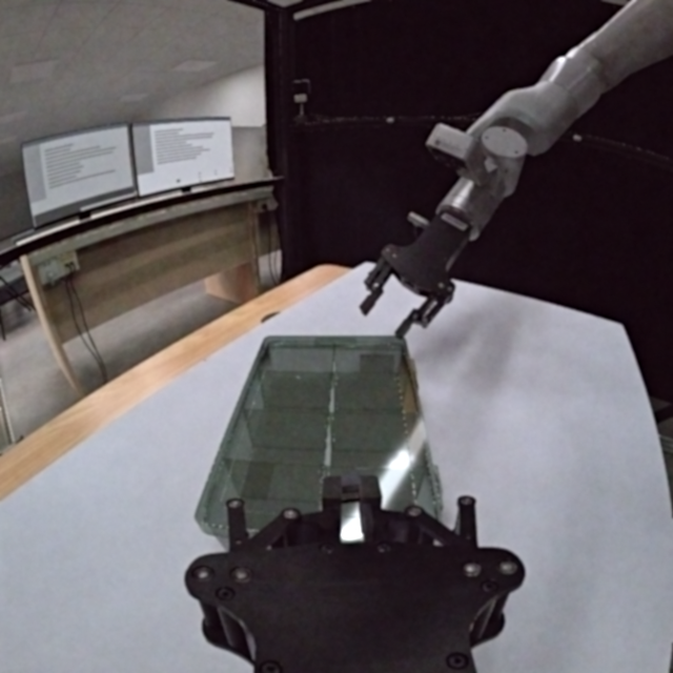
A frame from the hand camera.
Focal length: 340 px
Query: Pixel [572, 113] is how far from the camera? A rough figure will do.
Result: 33 cm
Query: Depth estimate for pixel [195, 241], please. A rough figure will do.
Result: 156 cm
Query: How far from the camera would you say pixel [422, 39] is? A rough figure will do.
Result: 94 cm
Query: Which of these two is further from the camera: pixel [399, 667], pixel [627, 273]?
Result: pixel [627, 273]
Query: distance camera pixel [434, 23]
A rough figure will do.
Result: 89 cm
